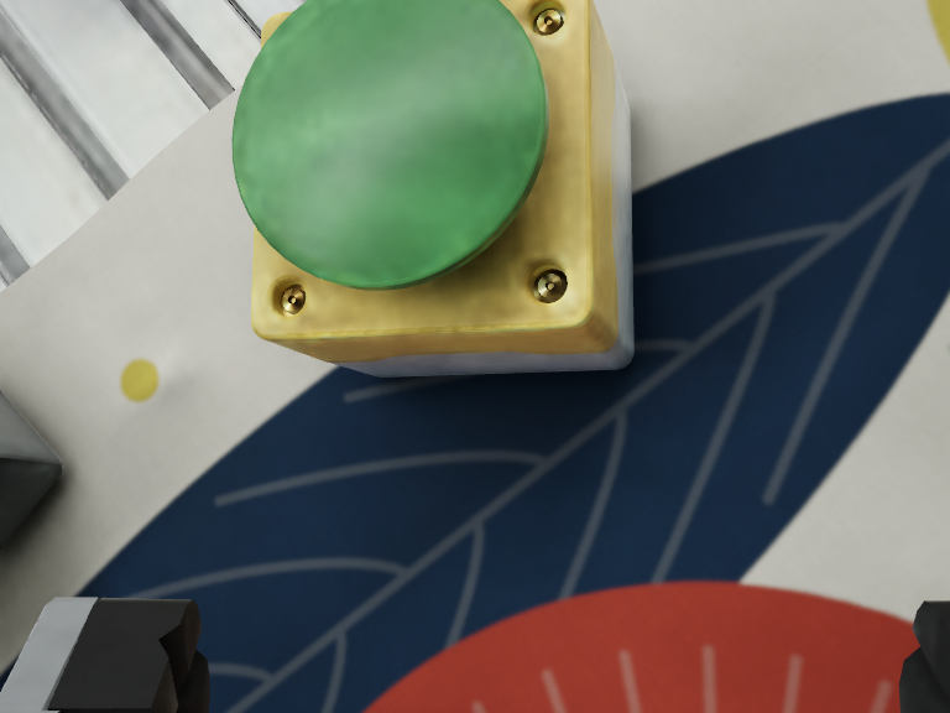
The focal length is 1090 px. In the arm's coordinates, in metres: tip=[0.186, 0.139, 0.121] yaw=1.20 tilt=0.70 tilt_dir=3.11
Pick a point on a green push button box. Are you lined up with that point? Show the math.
Green push button box: pixel (401, 120)
Spot straight below the gripper: (679, 578)
Error right in the picture: about -0.037 m
Error up in the picture: about 0.082 m
Picture right, in the arm's axes = (cos(yaw), sin(yaw)) = (cos(1.20), sin(1.20)) = (0.362, 0.932)
Picture up, in the arm's axes = (-sin(yaw), cos(yaw)) = (-0.932, 0.362)
Move = error right * picture right + error up * picture up = -0.037 * (0.362, 0.932) + 0.082 * (-0.932, 0.362) = (-0.090, -0.005) m
Target = tip + move = (0.186, 0.139) + (-0.090, -0.005) = (0.096, 0.134) m
Distance to move = sqrt((-0.090)^2 + (-0.005)^2) = 0.090 m
Lined up (within 0.02 m)? 0.090 >= 0.02, so no
